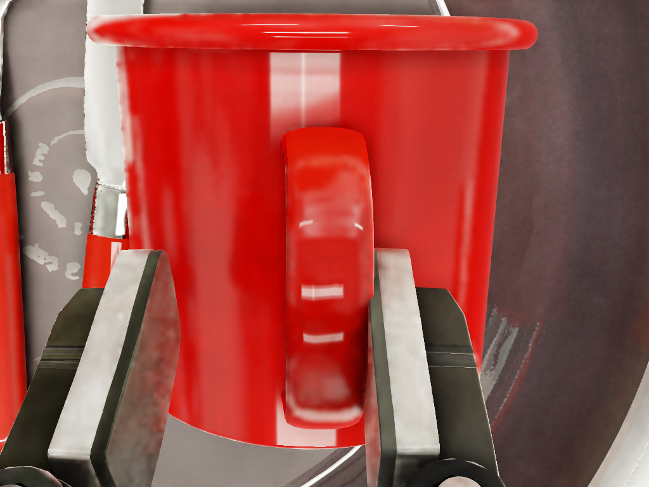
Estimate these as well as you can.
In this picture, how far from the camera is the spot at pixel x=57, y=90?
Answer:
It's about 20.1 centimeters away.
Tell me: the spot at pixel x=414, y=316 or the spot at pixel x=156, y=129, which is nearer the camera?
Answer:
the spot at pixel x=414, y=316
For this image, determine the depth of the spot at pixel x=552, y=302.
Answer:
Roughly 19.7 centimeters from the viewpoint.
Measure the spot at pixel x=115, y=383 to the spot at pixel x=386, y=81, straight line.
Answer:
Approximately 6.4 centimeters.
